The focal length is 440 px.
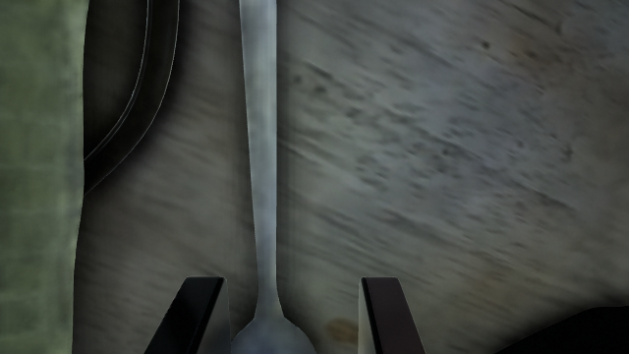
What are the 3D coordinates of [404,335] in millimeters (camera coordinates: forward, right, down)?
(61, 12, 22)

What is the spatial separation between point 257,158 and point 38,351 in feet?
0.22

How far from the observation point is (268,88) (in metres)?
0.10

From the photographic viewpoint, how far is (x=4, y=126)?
8.2cm

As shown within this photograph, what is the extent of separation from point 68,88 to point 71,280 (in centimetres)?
4.5

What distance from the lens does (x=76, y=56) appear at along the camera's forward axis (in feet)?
0.27

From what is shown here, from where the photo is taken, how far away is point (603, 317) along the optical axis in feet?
0.40

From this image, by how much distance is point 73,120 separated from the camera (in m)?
0.09

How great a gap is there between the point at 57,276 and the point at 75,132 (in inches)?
1.34

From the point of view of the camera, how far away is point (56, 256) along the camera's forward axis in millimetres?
98

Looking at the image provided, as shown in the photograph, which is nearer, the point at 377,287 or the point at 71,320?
the point at 377,287

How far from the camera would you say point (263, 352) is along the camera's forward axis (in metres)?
0.12

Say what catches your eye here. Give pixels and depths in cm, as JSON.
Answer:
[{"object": "spoon", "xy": [259, 99], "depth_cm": 10.2}]

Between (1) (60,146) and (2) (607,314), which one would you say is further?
(2) (607,314)

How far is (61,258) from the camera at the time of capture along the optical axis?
0.10 m

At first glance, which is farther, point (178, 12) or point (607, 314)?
point (607, 314)

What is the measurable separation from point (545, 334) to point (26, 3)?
0.471ft

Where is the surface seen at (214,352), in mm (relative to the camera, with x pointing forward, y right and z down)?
(69, -16, 27)
